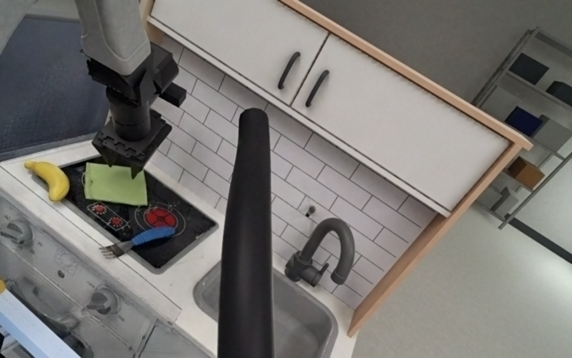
The oven knob @ 107,304 or the green cloth @ 114,183, which one's closer? oven knob
How far away does the yellow banana @ 57,191 sit from the point where this was shot in centimeters? Leave out the unit. 59.2
Can you tell me which is farther away, the cupboard door @ 348,76 or the point at 167,103? point at 167,103
What's the camera depth reading for the utensil @ 154,234 in centimeters? Leave out the unit. 62.4
